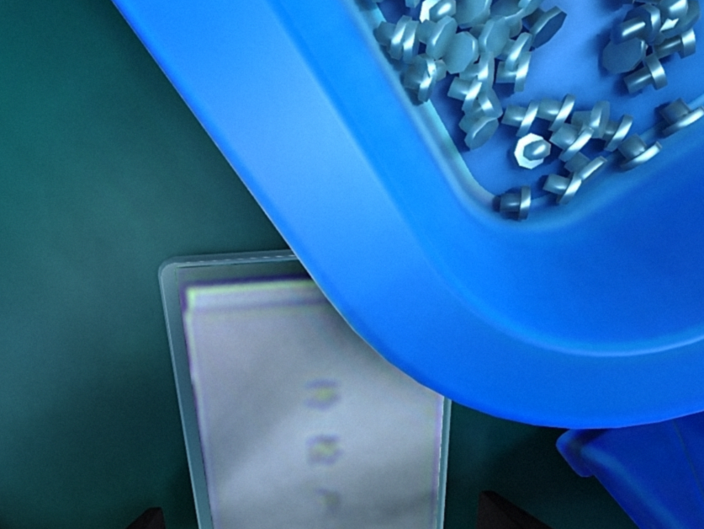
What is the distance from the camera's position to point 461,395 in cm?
6.2

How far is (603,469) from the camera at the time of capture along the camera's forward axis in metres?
0.096

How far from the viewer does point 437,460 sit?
0.100 metres

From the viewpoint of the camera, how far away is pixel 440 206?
0.067 metres

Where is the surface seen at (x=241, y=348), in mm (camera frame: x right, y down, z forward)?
(-23, 17, 85)

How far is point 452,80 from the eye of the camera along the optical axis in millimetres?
80

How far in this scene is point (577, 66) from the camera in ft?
0.272

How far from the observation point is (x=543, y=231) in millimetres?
84

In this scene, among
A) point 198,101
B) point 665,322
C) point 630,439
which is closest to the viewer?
point 198,101

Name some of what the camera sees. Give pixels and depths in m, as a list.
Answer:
- rivet (680,117): 0.085 m

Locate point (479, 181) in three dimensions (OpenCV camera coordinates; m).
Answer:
(0.023, -0.015, 0.085)

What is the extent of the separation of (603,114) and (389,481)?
84mm

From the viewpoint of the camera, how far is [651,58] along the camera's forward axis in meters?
0.080

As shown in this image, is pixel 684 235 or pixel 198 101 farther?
pixel 684 235

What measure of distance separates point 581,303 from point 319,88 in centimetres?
5.0

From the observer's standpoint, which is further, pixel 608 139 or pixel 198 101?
pixel 608 139

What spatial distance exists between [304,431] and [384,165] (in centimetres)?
6.4

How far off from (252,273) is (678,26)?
0.079m
